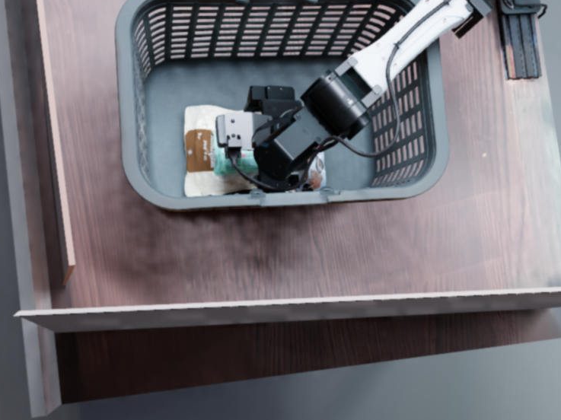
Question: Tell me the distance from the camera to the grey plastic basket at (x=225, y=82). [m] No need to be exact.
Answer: 1.7 meters.

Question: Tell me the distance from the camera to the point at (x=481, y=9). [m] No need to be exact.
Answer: 1.4 meters.

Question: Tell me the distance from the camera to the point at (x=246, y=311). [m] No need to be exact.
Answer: 1.1 meters.

